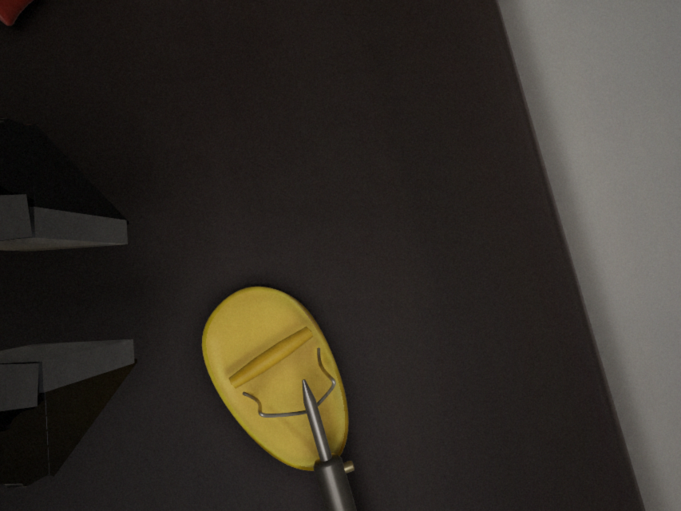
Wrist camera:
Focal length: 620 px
how much to move the arm left or right and up or down so it lines up with the soldering iron at <332, 499>
(in millimeters) 58 to the right / 64 down
Give me the in-plane correction for aiming the gripper at the point at <525, 113>. (in millimeters) 126 to the right / 68 up
After going 70 mm forward, am I still short of the soldering iron at <332, 499>? No
By how much should the gripper move forward to bring its tips level with the point at <442, 85> (millimeters)? 94
find the forward offset of the point at <225, 346> from the fingertips along the tool axis
(in millimeters) 57
What depth does the camera see the point at <525, 113> at (millimeters)? 248
Which side would I find the point at <442, 85> on relative to my fingers, left or right? right
